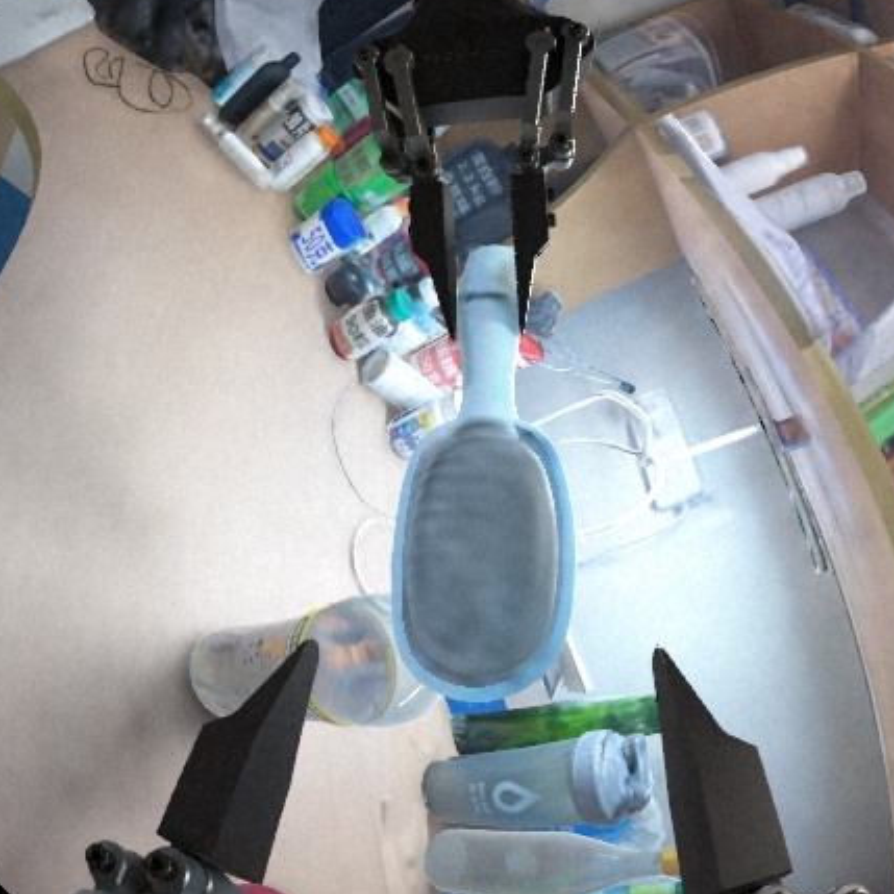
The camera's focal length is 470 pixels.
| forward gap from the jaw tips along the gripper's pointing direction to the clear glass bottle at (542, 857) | 1.5 inches |
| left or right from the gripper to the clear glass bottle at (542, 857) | Right |
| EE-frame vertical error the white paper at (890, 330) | Up by 1.7 inches |
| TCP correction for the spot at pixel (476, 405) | Left by 0.2 inches, then up by 1.3 inches |
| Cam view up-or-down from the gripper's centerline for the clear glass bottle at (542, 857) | Down |
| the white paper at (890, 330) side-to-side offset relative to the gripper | Right by 12.0 inches |
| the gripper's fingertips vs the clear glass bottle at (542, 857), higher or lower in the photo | Higher |
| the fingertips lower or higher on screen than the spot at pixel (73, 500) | Lower |
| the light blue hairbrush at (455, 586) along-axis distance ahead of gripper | 0.5 inches |
